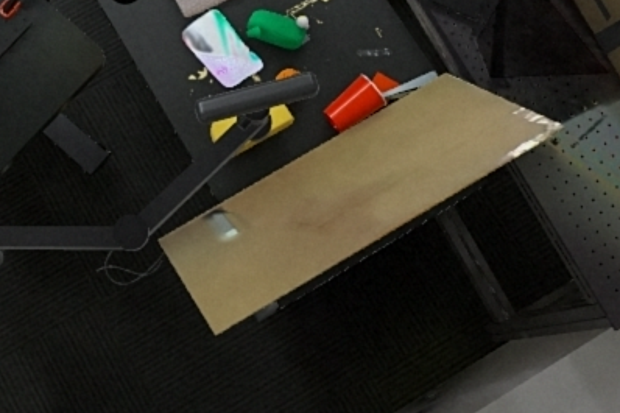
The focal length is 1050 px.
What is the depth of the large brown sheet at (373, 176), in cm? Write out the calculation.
Real size ≈ 63.2 cm
Endpoints: (186, 288), (504, 99)
Size in the image = sqrt((504 - 186)^2 + (288 - 99)^2) = 370 px
Depth = focal length * real size / size in the image = 1050 * 63.2 / 370 = 179.4 cm
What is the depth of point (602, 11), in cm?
189.0
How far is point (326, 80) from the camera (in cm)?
203.8
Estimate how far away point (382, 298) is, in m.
2.642
